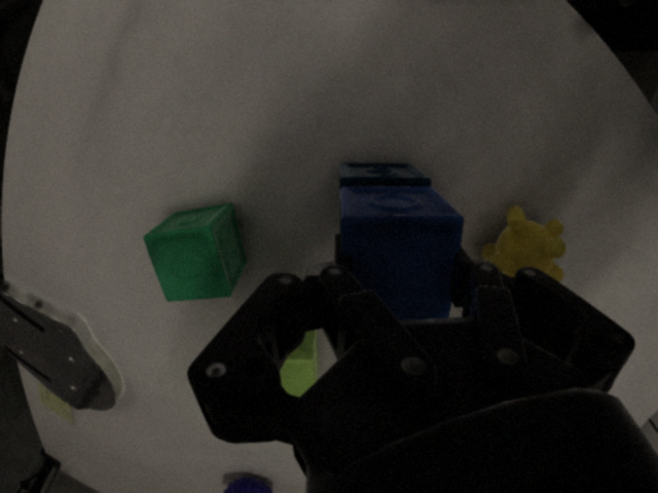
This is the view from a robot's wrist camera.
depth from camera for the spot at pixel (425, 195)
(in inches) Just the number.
6.8

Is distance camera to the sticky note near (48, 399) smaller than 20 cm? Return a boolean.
False

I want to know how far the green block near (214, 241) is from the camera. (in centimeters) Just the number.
20.8

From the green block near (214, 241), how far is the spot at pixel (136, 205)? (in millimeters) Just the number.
106

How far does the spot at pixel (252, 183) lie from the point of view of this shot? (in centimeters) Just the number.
24.6

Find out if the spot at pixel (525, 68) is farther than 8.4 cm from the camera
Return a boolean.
True

